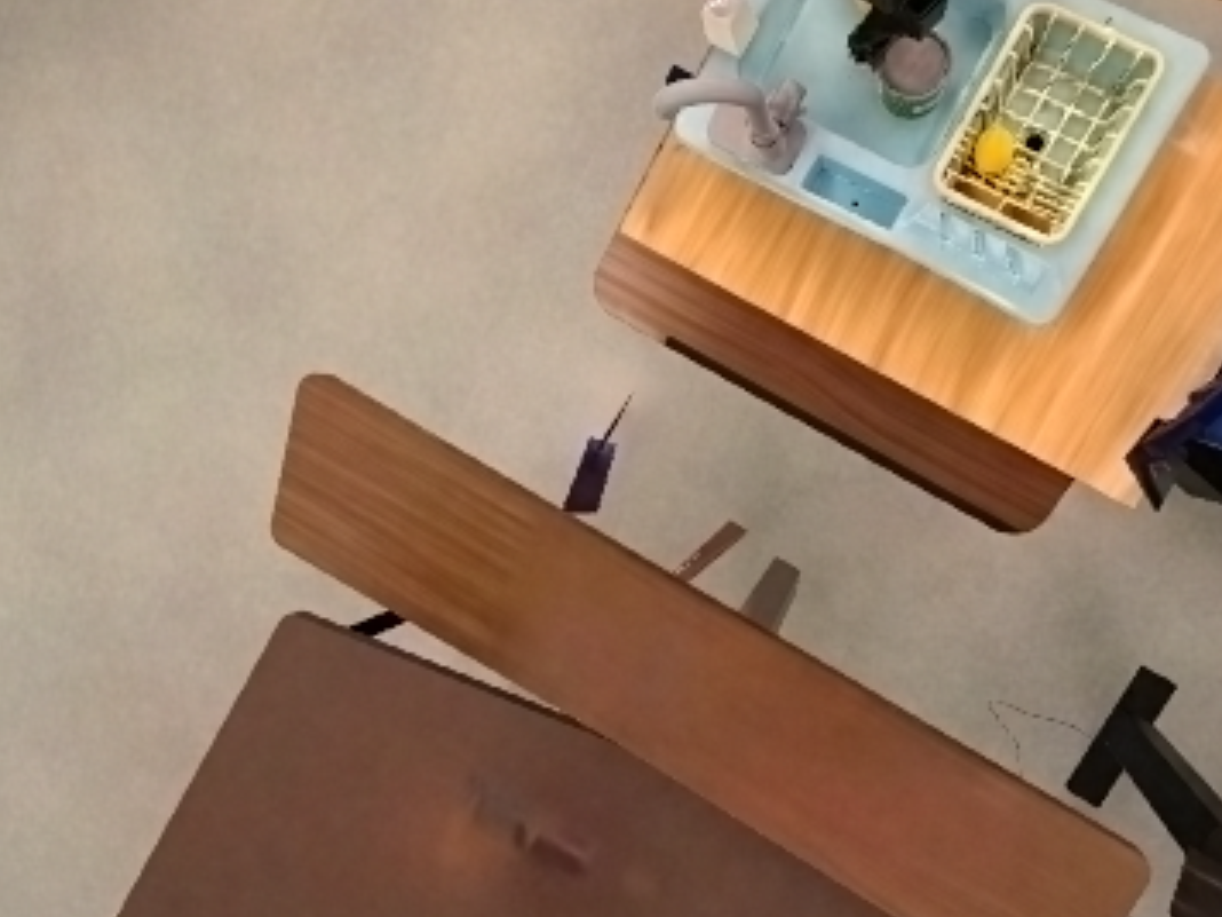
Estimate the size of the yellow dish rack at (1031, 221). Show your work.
Real span ≈ 18.7 cm
Opposite edges: (992, 222), (1101, 26)
Span in pixels = √((1101 - 992)² + (222 - 26)²) = 224 px
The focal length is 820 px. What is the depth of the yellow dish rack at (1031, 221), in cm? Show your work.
Depth = focal length · real span / span in pixels = 820 · 18.7 / 224 = 68.5 cm
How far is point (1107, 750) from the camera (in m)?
1.444
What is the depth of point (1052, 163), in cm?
76.2
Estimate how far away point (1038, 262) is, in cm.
70.9
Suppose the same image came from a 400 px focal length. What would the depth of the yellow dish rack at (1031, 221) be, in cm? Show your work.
Depth = focal length · real span / span in pixels = 400 · 18.7 / 224 = 33.4 cm
